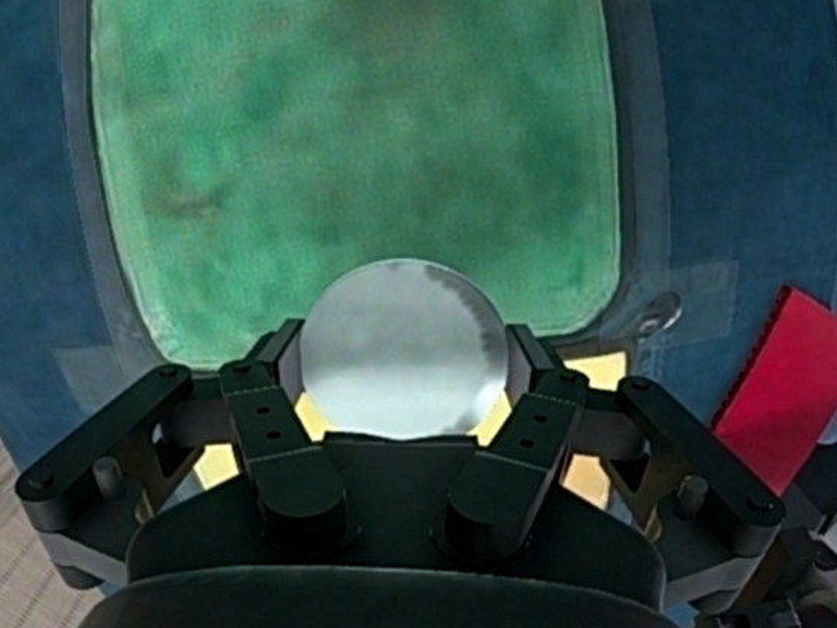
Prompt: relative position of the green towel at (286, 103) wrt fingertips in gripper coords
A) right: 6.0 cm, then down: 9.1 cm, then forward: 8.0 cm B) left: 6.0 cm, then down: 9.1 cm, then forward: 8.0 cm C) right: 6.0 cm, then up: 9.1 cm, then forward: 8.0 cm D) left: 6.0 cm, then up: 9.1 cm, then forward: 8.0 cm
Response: D) left: 6.0 cm, then up: 9.1 cm, then forward: 8.0 cm

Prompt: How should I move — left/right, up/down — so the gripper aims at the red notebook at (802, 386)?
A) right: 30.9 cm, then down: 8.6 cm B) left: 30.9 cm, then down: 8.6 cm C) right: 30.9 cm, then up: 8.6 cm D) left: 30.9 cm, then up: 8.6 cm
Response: A) right: 30.9 cm, then down: 8.6 cm

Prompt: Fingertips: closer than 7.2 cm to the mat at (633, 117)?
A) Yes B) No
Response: B) No

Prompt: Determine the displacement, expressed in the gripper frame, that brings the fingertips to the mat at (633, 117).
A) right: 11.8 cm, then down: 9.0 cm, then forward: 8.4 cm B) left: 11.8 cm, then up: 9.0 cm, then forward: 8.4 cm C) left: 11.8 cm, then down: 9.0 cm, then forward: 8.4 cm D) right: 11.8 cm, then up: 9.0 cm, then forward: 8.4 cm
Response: D) right: 11.8 cm, then up: 9.0 cm, then forward: 8.4 cm

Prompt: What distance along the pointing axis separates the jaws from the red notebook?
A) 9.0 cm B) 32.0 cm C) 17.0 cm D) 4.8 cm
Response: A) 9.0 cm

